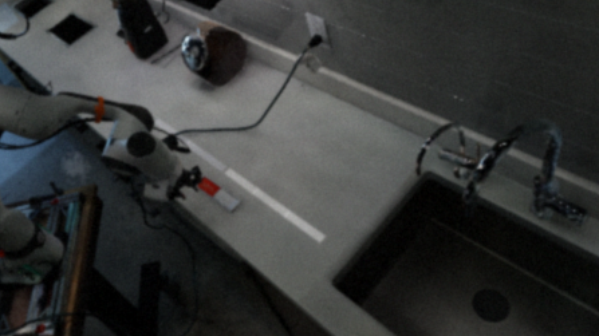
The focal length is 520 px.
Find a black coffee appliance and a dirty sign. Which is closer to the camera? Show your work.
Black coffee appliance: at (152, 36), depth ≈ 212.0 cm
Dirty sign: at (212, 192), depth ≈ 158.6 cm
Compare the depths: 158.6 < 212.0
Answer: dirty sign
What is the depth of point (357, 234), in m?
1.344
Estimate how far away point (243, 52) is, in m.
1.888
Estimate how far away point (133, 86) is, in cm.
207.7
